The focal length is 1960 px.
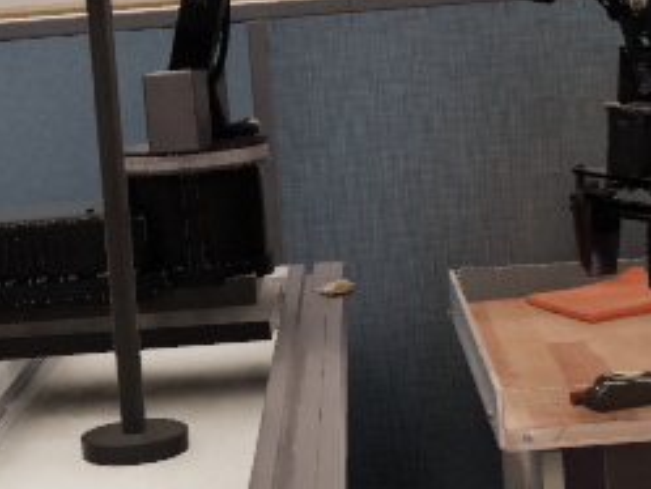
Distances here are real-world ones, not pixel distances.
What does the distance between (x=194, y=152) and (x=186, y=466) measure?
8.20 inches

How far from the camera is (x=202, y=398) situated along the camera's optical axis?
1.218 meters

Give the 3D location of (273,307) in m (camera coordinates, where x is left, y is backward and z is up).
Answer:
(0.032, -1.217, -0.039)

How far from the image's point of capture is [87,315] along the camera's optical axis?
1193mm

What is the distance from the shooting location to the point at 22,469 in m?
1.083

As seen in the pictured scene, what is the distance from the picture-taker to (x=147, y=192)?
46.93 inches

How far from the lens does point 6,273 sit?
118.7 cm

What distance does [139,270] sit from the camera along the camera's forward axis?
118.7cm

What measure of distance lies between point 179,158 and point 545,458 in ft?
0.921

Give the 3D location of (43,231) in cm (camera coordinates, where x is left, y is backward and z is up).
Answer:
(17.0, -118.3, 0.8)

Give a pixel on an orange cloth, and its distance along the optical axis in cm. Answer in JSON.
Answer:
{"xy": [584, 304], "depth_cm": 142.7}

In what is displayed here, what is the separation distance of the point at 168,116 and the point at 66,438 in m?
0.198

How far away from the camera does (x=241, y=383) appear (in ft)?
4.110

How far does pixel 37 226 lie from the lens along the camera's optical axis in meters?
1.184

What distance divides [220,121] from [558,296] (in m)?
0.361
